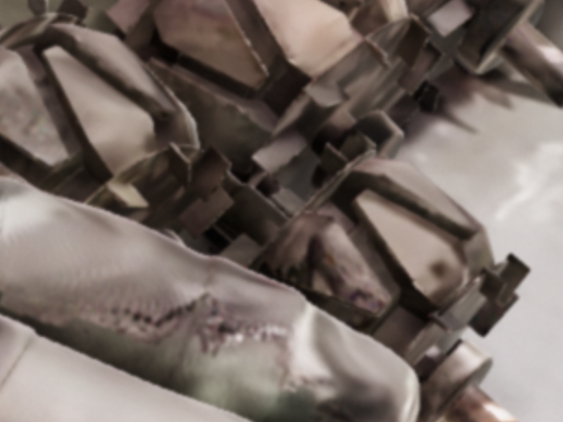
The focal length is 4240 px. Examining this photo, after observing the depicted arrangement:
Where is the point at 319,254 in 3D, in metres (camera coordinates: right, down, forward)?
(0.011, 0.013, 1.276)

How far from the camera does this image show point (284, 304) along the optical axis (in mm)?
1146

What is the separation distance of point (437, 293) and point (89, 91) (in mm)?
121

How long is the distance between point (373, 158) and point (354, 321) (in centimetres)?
6.6

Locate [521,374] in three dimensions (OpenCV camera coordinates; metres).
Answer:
(0.079, 0.054, 1.399)

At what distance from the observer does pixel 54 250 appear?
1140mm

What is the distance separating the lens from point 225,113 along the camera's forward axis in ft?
4.387

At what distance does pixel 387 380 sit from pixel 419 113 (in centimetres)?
33.5

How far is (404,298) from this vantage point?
1285mm

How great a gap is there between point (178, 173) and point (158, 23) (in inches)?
3.35

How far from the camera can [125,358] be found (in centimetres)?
114.1

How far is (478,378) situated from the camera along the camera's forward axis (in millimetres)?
1310

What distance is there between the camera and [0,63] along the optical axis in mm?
1273

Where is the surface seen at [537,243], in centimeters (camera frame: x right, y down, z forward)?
(8.8, 1.1, 144.6)

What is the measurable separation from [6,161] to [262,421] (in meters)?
0.172

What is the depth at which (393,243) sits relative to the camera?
127.9cm

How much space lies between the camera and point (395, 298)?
4.216 feet

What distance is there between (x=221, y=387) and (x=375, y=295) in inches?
5.61
